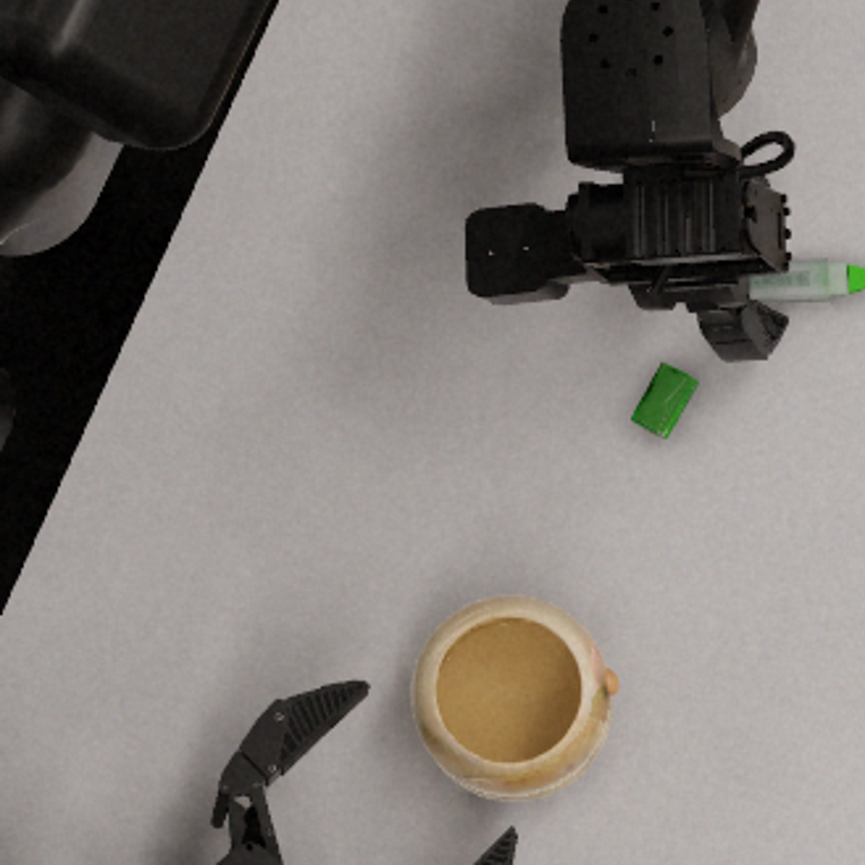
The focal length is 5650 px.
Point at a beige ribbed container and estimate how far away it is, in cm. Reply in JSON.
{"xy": [542, 716], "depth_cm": 312.8}
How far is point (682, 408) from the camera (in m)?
3.150
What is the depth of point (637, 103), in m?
2.837
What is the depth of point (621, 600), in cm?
314.5
